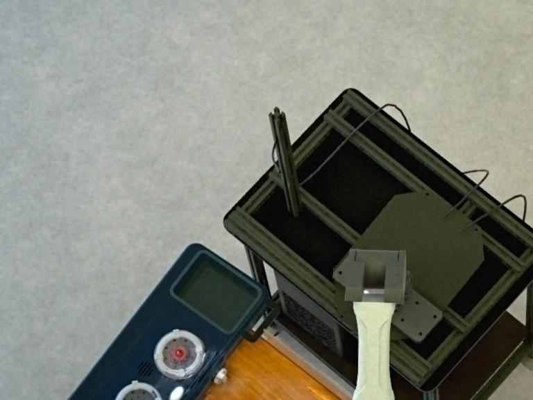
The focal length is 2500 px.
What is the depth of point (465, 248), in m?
4.39
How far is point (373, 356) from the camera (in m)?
3.93
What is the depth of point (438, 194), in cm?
445.8
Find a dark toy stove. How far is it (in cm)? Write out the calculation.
Pixel: (211, 301)
Endpoints: (132, 316), (214, 380)
Size in pixels = √((214 - 132)² + (380 - 316)²) = 104 px
Real size ≈ 18.4 cm
Distance = focal length × real size / size in pixels = 2500 × 18.4 / 104 = 442.3 cm
